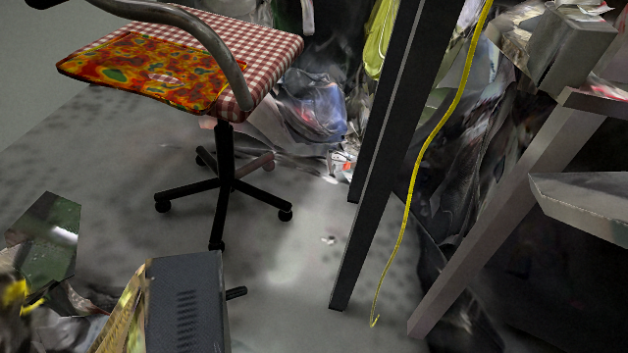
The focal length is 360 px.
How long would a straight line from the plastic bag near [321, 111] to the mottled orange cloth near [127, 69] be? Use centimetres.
Around 73.8 centimeters

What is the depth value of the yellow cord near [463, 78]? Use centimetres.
Around 27.8 centimeters

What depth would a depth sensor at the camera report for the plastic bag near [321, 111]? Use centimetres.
Around 129.9 centimeters

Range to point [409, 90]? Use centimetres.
Around 47.7 centimeters

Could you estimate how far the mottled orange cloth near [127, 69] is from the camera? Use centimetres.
Around 66.0 centimeters

